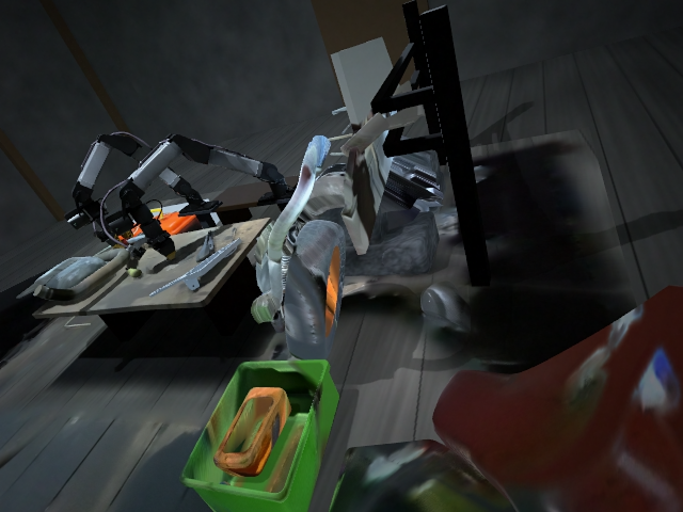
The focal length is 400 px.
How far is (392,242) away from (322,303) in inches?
17.17

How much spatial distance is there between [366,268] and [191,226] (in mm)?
1125

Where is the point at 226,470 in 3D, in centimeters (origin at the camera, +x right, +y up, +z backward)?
(-24.7, -46.3, -86.3)

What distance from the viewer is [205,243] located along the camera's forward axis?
1381 mm

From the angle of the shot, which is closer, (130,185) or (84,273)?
(130,185)

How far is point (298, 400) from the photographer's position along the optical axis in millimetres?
1003

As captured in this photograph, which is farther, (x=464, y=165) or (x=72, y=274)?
(x=72, y=274)

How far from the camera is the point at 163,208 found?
2.37m

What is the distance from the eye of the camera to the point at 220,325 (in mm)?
1311

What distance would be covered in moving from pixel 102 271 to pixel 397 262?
3.174 ft

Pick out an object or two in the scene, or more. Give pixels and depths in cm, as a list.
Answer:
- grey rounded shell (440,300): 109.5 cm
- partly disassembled vehicle (294,272): 89.9 cm
- grey exhaust muffler (81,271): 134.8 cm
- orange open container (260,417): 99.4 cm
- white bracket (193,274): 112.8 cm
- green plastic box (297,464): 74.5 cm

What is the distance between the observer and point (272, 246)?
82.7 cm

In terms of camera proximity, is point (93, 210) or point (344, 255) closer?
point (344, 255)

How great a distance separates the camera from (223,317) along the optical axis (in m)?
1.30

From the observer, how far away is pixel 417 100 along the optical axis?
0.91 m

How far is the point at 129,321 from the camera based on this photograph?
1.52 m

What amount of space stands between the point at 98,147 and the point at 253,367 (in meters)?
1.08

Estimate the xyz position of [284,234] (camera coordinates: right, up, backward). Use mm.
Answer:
(-113, 43, -789)
